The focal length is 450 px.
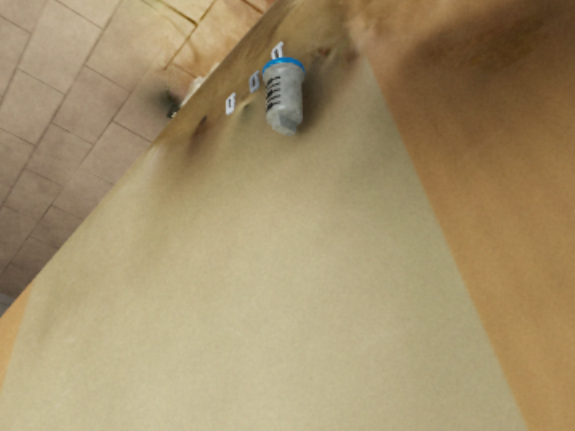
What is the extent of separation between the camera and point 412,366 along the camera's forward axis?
0.107m

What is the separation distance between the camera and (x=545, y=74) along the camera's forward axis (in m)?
0.105

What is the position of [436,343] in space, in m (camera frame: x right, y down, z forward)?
(0.030, 0.026, 0.105)

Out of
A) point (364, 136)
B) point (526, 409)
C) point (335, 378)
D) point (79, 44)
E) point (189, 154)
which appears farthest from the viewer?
point (79, 44)

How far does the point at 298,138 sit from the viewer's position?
0.167 m

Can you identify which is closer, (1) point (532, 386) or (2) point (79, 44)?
(1) point (532, 386)

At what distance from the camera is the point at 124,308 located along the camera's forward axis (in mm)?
233

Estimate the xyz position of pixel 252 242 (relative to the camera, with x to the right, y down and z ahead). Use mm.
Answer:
(-14, 9, 167)

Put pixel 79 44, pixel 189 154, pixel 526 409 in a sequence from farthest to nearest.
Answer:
1. pixel 79 44
2. pixel 189 154
3. pixel 526 409

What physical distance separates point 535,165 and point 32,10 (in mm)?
1877

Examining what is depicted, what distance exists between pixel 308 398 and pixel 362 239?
43 millimetres

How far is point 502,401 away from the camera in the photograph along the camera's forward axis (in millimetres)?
93

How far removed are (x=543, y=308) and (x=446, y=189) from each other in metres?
0.033

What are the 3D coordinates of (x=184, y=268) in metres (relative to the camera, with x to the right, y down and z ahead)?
(-0.046, 0.022, 0.199)

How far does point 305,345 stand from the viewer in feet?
0.434

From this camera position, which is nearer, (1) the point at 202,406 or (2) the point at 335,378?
(2) the point at 335,378

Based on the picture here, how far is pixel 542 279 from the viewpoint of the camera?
0.307ft

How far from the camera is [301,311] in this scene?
0.450 feet

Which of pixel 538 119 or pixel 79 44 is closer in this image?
pixel 538 119

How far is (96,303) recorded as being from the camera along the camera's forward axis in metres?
0.266

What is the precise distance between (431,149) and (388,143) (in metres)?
0.015

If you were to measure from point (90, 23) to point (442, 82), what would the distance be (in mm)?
1763
